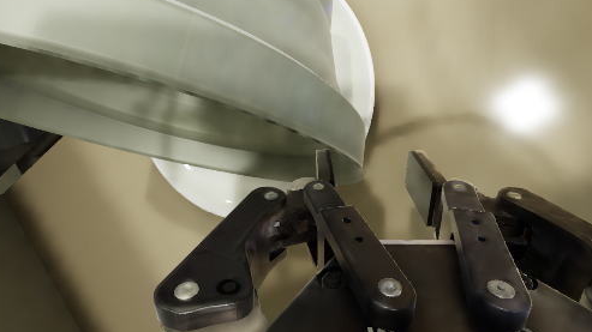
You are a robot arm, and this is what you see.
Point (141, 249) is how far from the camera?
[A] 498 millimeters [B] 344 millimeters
[B]
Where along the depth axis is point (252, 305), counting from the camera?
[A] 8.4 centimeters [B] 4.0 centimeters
[A]
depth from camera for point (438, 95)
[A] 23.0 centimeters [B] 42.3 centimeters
[A]
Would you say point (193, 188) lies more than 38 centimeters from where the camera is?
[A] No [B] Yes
[A]
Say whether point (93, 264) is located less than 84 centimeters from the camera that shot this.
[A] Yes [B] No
[A]
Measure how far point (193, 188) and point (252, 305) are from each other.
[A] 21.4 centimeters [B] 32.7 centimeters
[A]
